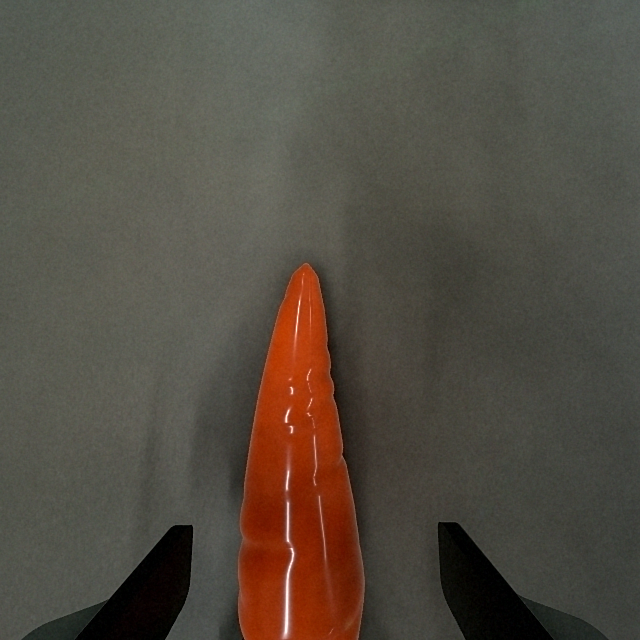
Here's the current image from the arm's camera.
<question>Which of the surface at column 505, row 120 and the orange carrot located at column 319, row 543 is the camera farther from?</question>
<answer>the surface at column 505, row 120</answer>
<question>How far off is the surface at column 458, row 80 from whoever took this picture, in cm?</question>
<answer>14.0cm</answer>
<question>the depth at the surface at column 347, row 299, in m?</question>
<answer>0.123m</answer>
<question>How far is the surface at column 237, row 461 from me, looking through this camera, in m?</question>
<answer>0.113m</answer>
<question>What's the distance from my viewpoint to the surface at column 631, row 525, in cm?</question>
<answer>11.2cm</answer>
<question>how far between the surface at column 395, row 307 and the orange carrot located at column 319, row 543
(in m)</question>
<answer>0.094m</answer>
